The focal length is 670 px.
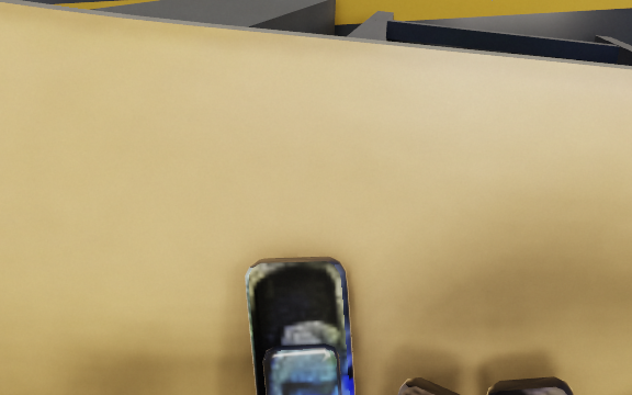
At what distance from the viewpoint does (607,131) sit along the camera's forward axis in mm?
136

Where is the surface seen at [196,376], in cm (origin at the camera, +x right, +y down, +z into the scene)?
(-2.8, 4.4, 17.2)

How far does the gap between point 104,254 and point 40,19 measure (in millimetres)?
50

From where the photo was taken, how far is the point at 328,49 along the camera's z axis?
0.141 m

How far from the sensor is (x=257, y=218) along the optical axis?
0.510 ft

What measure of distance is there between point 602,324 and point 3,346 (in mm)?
142

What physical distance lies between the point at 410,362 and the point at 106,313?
72mm

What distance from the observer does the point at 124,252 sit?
16.3cm

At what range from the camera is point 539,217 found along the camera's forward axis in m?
0.144

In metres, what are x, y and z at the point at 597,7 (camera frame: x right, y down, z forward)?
(0.514, -0.351, 1.184)

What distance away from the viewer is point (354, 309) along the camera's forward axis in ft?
0.521

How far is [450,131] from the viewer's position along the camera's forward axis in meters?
0.142

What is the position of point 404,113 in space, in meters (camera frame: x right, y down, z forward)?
(0.019, -0.017, 0.142)

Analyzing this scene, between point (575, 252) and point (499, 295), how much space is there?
0.020 m

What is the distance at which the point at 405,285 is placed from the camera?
155 mm

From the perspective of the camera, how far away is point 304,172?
0.150m
